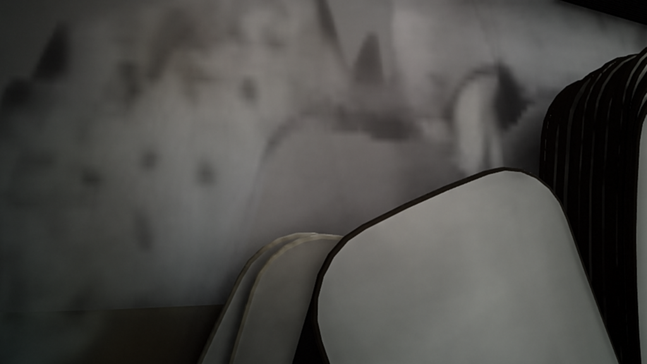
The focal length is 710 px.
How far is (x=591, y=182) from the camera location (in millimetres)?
212

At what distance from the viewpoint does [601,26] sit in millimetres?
270

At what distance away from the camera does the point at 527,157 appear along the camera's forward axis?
246 millimetres

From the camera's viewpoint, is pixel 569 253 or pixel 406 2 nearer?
pixel 569 253

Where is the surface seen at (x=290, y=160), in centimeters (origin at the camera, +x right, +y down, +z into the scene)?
(-1.0, -0.7, 21.3)

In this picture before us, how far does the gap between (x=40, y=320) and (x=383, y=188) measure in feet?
0.349

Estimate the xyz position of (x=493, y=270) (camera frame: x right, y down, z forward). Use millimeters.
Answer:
(40, 21, 166)

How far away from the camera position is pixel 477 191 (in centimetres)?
16.4

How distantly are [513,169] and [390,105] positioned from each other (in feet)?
0.226

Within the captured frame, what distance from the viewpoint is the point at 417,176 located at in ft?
0.749

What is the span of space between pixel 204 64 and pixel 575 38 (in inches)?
5.61

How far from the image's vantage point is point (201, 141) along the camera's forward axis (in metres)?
0.204

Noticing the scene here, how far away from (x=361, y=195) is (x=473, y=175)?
0.060 metres

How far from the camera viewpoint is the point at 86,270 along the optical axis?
186mm

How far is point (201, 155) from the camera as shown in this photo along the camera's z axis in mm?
203

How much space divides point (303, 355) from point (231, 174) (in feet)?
0.184

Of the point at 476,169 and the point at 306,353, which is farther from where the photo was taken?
the point at 476,169

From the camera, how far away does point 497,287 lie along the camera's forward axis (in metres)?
0.167

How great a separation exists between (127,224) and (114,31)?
0.055 m

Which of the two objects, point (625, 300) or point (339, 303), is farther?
point (625, 300)

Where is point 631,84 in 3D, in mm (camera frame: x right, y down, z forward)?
(87, -27, 199)

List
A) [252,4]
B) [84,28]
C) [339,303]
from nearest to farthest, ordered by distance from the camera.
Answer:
[339,303]
[84,28]
[252,4]

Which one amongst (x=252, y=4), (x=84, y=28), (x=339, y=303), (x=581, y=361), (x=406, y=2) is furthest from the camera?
(x=406, y=2)
